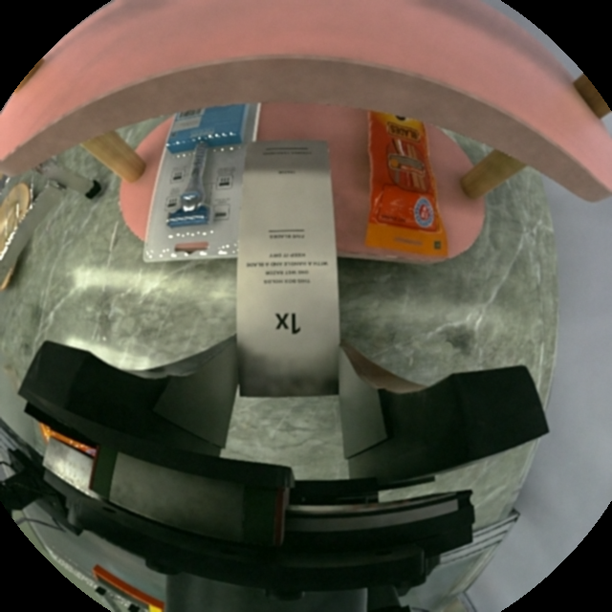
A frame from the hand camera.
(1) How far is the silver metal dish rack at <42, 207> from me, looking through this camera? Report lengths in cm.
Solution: 15.7 cm
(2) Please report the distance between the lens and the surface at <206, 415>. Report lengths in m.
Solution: 0.087 m
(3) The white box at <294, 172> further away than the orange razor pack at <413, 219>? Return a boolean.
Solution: false
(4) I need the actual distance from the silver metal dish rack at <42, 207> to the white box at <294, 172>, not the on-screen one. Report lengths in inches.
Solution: 11.9 in
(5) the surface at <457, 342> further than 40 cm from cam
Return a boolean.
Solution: false
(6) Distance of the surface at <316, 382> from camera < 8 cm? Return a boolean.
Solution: false
